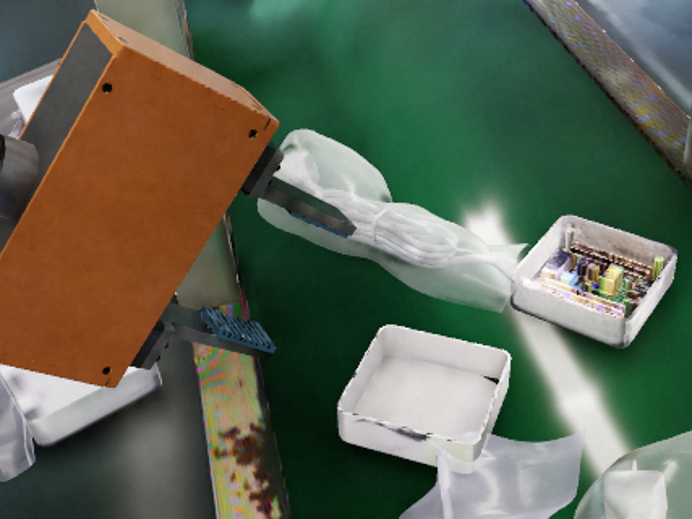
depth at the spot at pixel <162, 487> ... 61.4 cm
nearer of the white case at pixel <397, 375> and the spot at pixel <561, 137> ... The white case at pixel <397, 375>
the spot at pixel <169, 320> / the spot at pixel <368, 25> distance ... 68.6 cm
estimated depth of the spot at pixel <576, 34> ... 102.9 cm
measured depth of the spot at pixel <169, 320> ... 49.4 cm
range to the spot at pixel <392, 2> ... 114.2 cm
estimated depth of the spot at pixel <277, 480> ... 60.9 cm
